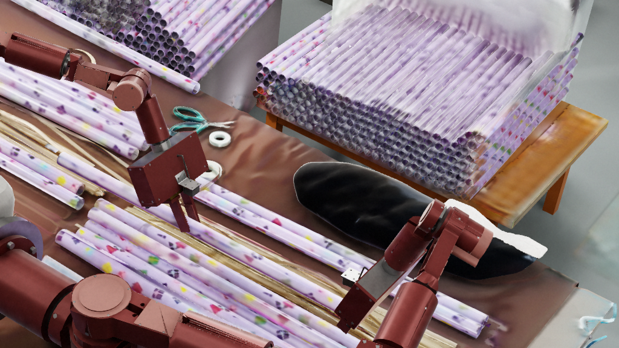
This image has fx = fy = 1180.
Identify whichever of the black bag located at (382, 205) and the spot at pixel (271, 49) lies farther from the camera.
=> the spot at pixel (271, 49)
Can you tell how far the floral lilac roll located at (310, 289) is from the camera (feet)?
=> about 7.2 feet
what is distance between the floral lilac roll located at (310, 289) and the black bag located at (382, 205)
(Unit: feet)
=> about 1.2 feet
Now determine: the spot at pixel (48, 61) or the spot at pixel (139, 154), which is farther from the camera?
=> the spot at pixel (139, 154)
